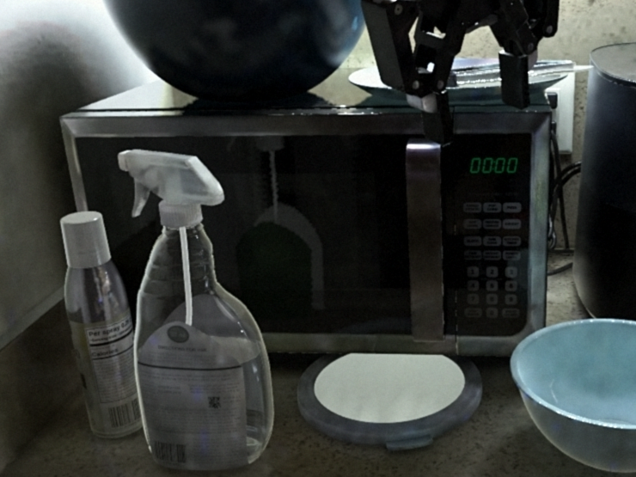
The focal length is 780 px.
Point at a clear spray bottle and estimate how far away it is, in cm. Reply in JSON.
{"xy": [212, 357], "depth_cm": 64.0}
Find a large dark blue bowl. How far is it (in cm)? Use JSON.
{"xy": [248, 59], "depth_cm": 71.9}
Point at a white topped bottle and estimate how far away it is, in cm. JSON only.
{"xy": [102, 339], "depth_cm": 69.1}
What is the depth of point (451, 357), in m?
0.825
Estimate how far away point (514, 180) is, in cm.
73.1
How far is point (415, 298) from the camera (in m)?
0.741
